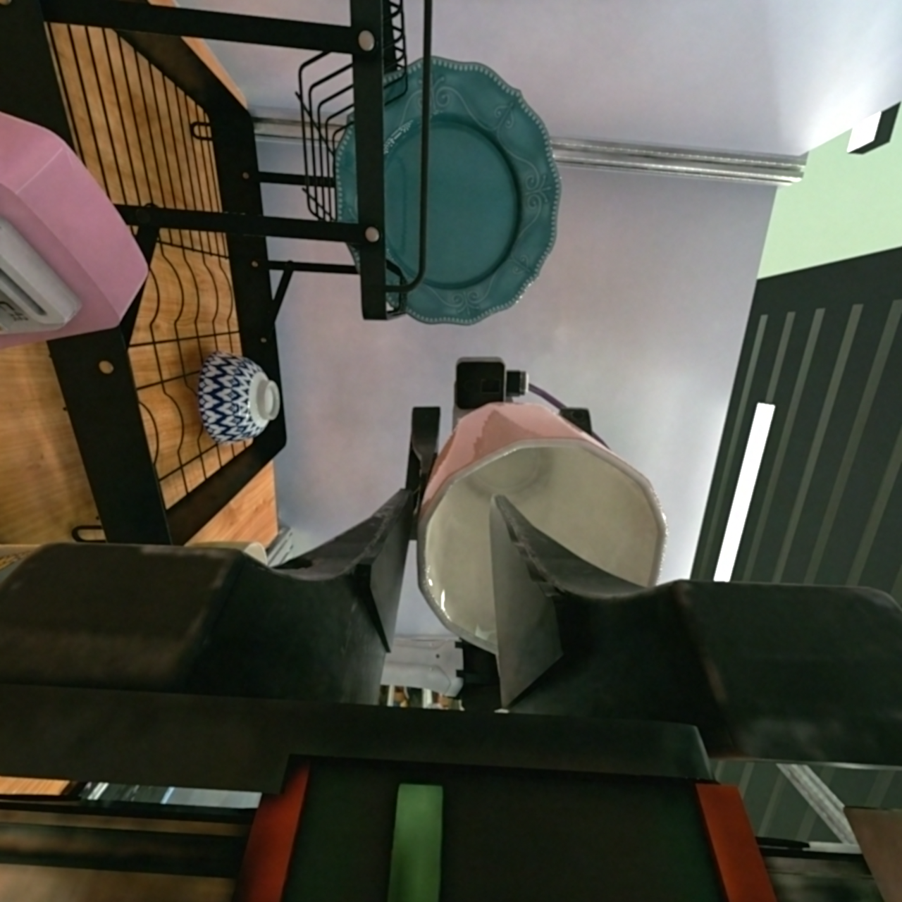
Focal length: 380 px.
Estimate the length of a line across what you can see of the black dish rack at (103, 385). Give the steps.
Physical size: about 38.5 cm
Opposite edges: (216, 11), (216, 515)
Size in the image = 515 - 11 = 504 px
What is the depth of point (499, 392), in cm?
31.4
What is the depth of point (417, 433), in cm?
26.4
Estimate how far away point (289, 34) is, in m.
0.208
